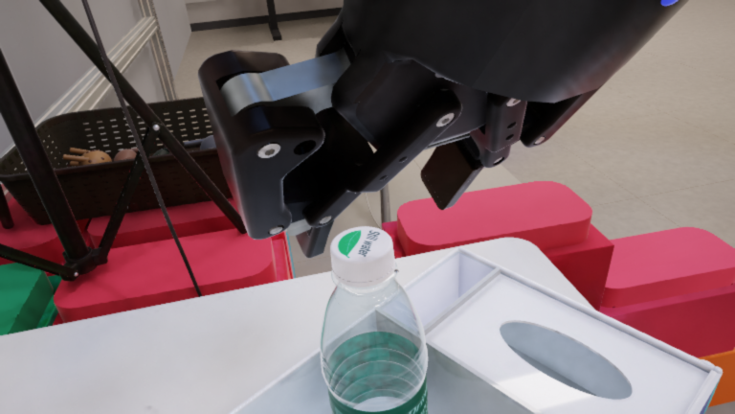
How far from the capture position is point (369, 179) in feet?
0.494

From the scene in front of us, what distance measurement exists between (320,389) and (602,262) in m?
0.524

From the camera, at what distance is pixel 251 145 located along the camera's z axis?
11.3 cm

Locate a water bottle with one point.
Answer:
(360, 333)

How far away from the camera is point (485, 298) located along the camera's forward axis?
0.384 metres

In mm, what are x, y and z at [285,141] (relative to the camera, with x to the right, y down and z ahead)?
(-19, -15, 118)

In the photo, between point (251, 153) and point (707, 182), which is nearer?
point (251, 153)

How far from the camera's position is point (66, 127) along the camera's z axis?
3.092 feet

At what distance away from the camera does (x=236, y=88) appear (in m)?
0.117

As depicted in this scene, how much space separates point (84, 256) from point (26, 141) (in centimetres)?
16.0

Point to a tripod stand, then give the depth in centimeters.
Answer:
(28, 142), 55.2 centimeters

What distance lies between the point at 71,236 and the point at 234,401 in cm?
35.3

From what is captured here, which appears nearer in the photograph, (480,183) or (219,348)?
(219,348)

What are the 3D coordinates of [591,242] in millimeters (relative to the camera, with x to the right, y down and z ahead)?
(321, 51, 719)

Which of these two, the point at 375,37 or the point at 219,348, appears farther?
the point at 219,348

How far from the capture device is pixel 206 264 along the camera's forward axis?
0.667m

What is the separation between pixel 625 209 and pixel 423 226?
116.2cm

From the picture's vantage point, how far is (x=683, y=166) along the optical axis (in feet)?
5.980

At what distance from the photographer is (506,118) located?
0.157m
